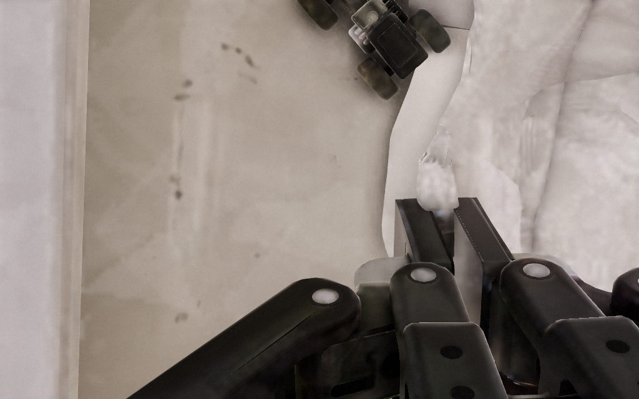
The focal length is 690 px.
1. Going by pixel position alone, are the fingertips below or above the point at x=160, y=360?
above
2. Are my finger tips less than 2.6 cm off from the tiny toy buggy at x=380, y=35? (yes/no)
no
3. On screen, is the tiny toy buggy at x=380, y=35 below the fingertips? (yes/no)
no
